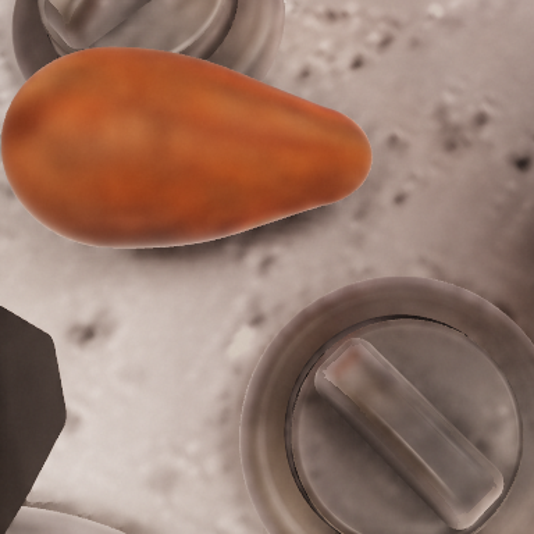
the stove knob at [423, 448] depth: 0.119 m
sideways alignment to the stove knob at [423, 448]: Right: 0.007 m
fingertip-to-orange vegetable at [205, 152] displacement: Left: 0.025 m, up: 0.014 m and forward: 0.040 m
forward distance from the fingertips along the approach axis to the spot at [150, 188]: 0.038 m
